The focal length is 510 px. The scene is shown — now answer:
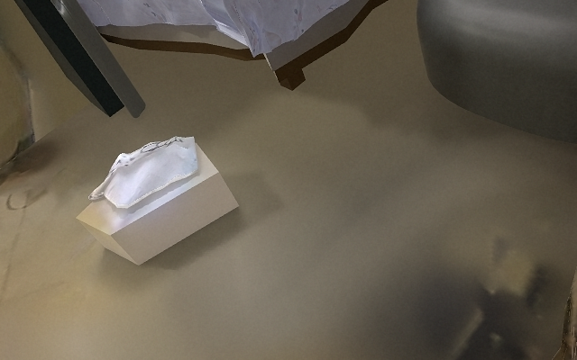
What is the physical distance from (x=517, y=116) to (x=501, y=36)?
0.493ft

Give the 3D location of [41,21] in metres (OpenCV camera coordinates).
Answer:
(-0.625, -0.402, 1.281)

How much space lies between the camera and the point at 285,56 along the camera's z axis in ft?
3.30

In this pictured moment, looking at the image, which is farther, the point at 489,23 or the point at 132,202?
the point at 132,202

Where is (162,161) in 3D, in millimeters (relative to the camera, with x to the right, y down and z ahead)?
(-261, -38, 1052)

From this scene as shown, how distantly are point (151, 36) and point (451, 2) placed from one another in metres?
0.73

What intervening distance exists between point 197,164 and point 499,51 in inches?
23.51

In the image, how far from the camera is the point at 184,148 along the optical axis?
3.513 feet

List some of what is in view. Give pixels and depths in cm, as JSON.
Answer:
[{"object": "beige carton", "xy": [143, 223], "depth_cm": 100.8}, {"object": "long grey black slab", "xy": [114, 76], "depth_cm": 136.1}, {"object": "white cloth", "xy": [122, 179], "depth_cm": 104.3}]

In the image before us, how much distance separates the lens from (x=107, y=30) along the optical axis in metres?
1.36

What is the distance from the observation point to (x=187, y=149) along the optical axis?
3.507 feet

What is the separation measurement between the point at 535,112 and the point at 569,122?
5.3cm

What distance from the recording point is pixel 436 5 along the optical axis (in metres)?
0.93

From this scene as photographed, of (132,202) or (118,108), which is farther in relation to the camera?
(118,108)

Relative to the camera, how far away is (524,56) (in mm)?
798

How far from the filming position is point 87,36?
4.185 feet

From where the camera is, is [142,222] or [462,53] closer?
[462,53]

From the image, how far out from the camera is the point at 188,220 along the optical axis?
105.4 centimetres
